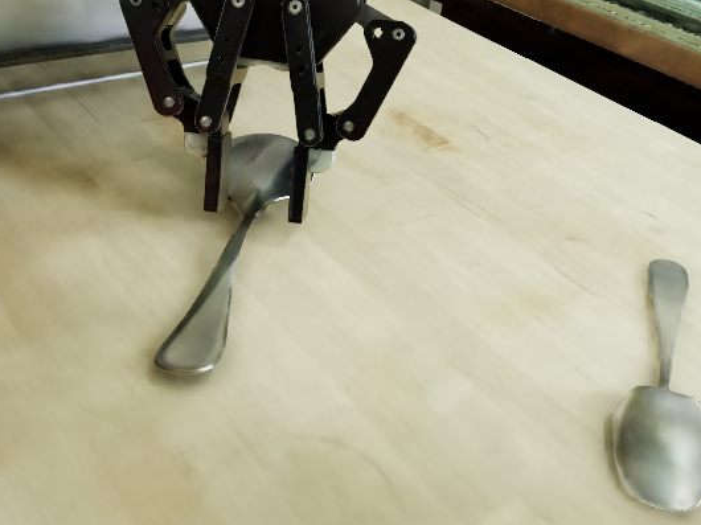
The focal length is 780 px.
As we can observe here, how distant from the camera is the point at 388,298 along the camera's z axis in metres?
0.359

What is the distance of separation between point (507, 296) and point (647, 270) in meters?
0.083

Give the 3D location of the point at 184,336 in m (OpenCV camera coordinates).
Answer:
(-0.067, 0.030, 0.321)

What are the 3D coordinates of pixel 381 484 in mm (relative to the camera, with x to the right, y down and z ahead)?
(11, 78, 273)

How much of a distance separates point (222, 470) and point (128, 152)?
0.234m

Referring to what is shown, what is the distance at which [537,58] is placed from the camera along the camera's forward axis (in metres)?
0.862

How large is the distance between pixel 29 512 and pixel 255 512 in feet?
0.232

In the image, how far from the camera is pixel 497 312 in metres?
0.357

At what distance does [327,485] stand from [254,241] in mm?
151

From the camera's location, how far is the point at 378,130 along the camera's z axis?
1.641ft

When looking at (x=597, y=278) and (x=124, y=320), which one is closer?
(x=124, y=320)

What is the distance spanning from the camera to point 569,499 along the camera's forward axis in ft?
0.900

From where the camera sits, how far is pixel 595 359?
0.337 m

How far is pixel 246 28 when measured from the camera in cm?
35.4

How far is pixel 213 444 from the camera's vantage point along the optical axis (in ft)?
0.925

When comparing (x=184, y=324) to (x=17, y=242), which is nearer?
(x=184, y=324)

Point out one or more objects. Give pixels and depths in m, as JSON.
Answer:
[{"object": "silver spoon", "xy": [254, 179], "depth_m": 0.412}]
